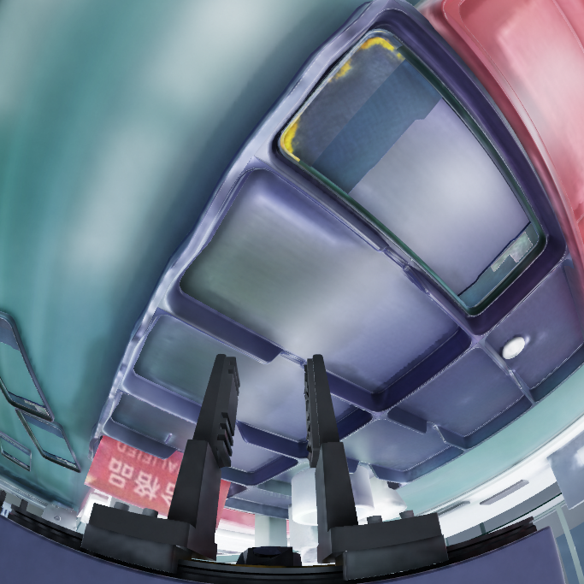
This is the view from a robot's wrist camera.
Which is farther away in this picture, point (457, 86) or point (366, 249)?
Point (366, 249)
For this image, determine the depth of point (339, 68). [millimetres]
Approximately 109 mm
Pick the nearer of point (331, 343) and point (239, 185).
Point (239, 185)
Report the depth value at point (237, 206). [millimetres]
Approximately 146 mm
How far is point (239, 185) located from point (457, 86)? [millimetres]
Approximately 119 mm
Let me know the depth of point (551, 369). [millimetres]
Approximately 239 mm
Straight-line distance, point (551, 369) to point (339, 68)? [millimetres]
Approximately 339 mm
